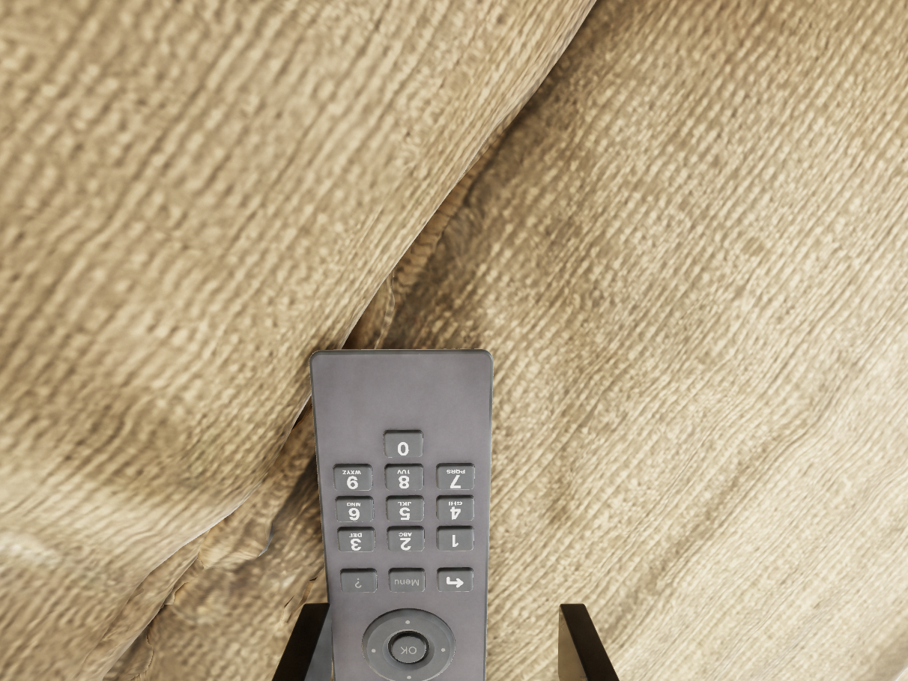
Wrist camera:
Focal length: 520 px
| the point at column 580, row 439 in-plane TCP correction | Right by 4 cm, then up by 5 cm. |
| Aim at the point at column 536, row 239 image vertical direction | Up. |
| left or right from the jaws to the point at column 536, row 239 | Right. |
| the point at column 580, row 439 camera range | 16 cm. |
